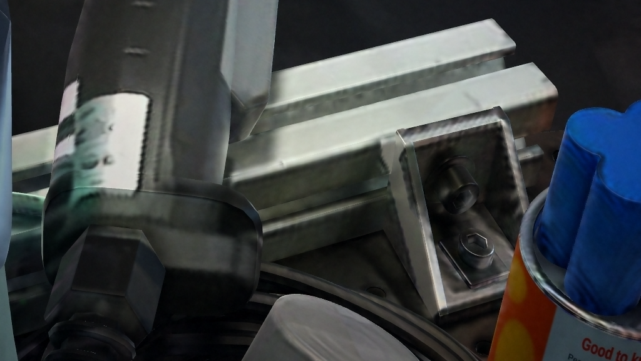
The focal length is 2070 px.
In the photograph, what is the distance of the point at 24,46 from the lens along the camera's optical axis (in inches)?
26.91

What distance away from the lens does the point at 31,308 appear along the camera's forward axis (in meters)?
0.560

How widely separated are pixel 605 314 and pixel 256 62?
11.7 centimetres

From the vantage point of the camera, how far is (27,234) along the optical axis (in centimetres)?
54.2

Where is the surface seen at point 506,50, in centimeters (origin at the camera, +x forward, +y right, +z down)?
(62.7, 5.6, -3.9)

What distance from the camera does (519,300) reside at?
0.541 m

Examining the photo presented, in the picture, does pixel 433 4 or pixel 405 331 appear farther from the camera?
pixel 433 4

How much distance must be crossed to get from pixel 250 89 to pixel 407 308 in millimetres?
86

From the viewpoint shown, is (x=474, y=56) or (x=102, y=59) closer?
(x=102, y=59)

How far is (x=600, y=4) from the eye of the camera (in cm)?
74.0

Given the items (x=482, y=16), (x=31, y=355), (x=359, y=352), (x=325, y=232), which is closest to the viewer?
(x=359, y=352)

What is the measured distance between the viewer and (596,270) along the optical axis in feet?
1.712

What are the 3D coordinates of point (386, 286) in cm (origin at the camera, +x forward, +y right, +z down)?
(60.0, 1.9, 3.1)

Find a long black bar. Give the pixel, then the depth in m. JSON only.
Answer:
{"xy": [141, 237], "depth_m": 0.487}

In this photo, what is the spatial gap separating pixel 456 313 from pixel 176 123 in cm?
11.8

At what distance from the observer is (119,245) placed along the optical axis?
0.483 metres

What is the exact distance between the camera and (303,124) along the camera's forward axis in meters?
0.587

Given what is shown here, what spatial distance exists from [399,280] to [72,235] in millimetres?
135
